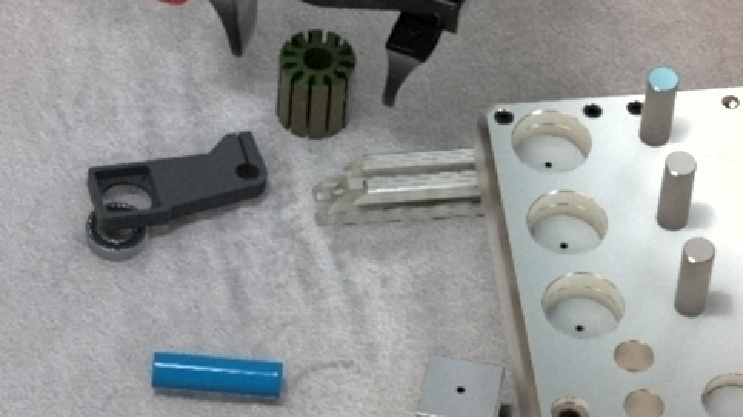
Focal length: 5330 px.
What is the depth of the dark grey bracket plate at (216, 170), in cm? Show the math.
Real span ≈ 9.5 cm
Opposite edges: (92, 204), (264, 162)
Apparent span = √((264 − 92)² + (204 − 162)²) = 177 px
Distance from the camera = focal length × real span ÷ apparent span = 5330 × 9.5 ÷ 177 = 286.1 cm
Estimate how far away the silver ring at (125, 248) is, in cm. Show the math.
Real span ≈ 3.0 cm
Opposite edges: (86, 231), (142, 249)
Apparent span = √((142 − 86)² + (249 − 231)²) = 59 px
Distance from the camera = focal length × real span ÷ apparent span = 5330 × 3.0 ÷ 59 = 271.0 cm
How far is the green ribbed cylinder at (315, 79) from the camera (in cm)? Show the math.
Real span ≈ 5.8 cm
Opposite edges: (311, 139), (319, 29)
Apparent span = √((319 − 311)² + (139 − 29)²) = 110 px
Distance from the camera = focal length × real span ÷ apparent span = 5330 × 5.8 ÷ 110 = 281.0 cm
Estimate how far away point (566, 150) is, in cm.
271.1
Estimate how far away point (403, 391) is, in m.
2.675
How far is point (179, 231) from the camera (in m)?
2.733
